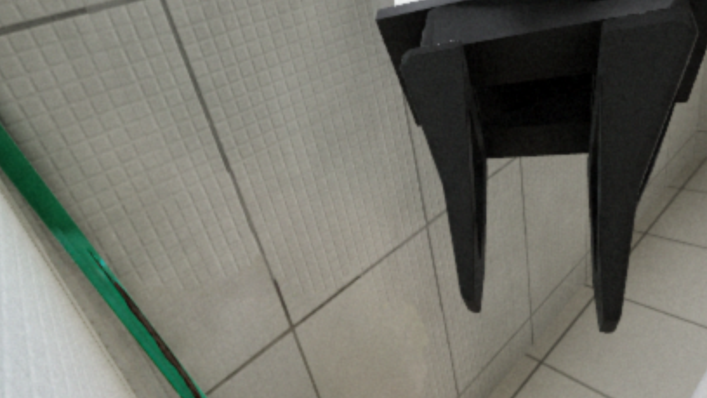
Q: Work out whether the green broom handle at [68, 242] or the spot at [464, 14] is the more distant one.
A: the green broom handle at [68, 242]
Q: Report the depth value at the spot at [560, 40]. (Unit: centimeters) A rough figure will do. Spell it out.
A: thirteen centimetres
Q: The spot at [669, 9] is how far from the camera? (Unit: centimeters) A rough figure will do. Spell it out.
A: eleven centimetres
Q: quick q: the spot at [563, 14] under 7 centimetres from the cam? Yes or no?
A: no
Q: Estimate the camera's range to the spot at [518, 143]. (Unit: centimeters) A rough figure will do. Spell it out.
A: seventeen centimetres
